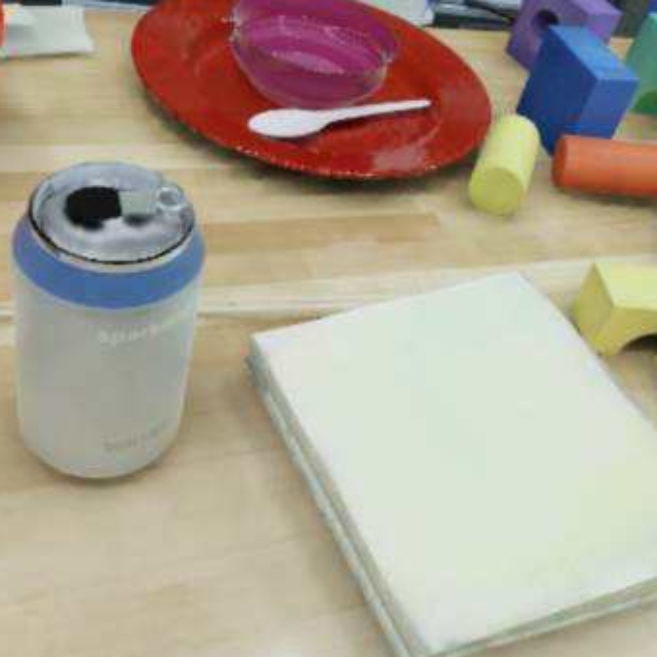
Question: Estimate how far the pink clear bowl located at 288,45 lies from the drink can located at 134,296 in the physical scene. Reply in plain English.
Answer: Roughly 15.9 inches in a straight line.

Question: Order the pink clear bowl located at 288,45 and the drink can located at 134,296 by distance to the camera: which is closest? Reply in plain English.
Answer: the drink can

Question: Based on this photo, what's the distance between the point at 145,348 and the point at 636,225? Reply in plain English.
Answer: About 15.7 inches, straight-line.

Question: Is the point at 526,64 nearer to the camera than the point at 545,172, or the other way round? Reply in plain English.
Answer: It's the point at 545,172.

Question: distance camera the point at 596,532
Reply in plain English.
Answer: Depth: 13.7 inches.

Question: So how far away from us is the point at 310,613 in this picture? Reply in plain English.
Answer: Estimated at 13.3 inches.

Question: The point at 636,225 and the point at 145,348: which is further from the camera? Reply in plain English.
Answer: The point at 636,225 lies farther out.

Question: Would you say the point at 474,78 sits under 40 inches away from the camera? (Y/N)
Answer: Y

